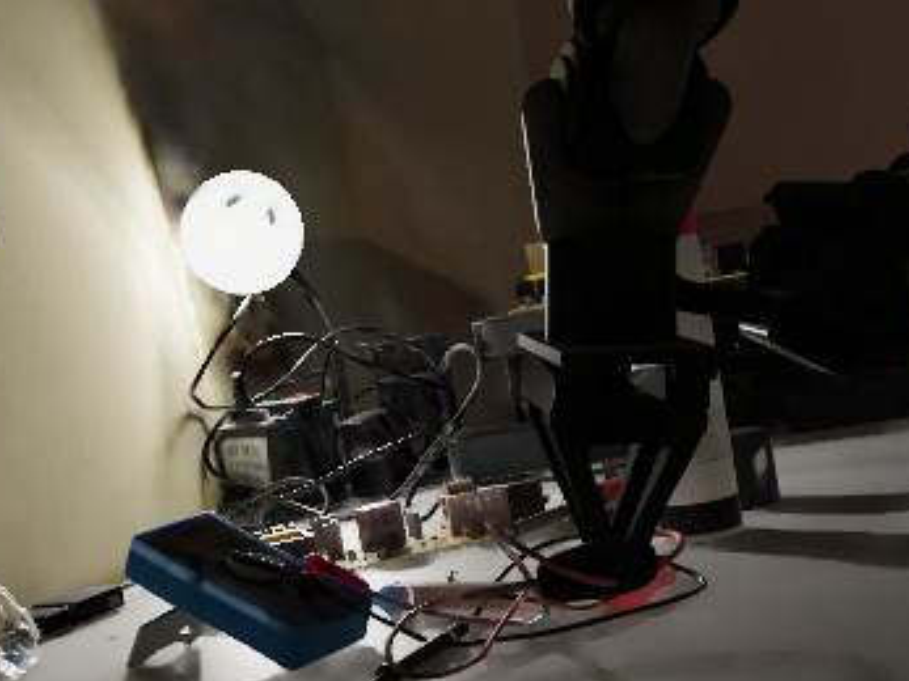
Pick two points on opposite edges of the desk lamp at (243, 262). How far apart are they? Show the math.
Actual size ≈ 10.4 cm
Edge pixels: (196, 277), (303, 245)
Size in the image = √((303 − 196)² + (277 − 245)²) = 112 px
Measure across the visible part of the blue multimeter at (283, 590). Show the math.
Actual size ≈ 11.9 cm
Edge pixels: (141, 588), (363, 592)
Size in the image = √((363 − 141)² + (592 − 588)²) = 222 px
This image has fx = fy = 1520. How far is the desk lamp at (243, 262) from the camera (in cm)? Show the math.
Depth = focal length × actual size / size in the image = 1520 × 10.4 / 112 = 141.1 cm
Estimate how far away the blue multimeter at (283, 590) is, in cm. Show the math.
Depth = focal length × actual size / size in the image = 1520 × 11.9 / 222 = 81.5 cm
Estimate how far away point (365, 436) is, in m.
1.398
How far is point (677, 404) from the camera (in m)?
0.629
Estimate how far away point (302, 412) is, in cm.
137.9
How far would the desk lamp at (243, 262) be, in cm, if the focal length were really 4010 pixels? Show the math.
Depth = focal length × actual size / size in the image = 4010 × 10.4 / 112 = 372.4 cm
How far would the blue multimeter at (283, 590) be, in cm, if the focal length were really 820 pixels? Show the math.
Depth = focal length × actual size / size in the image = 820 × 11.9 / 222 = 44.0 cm
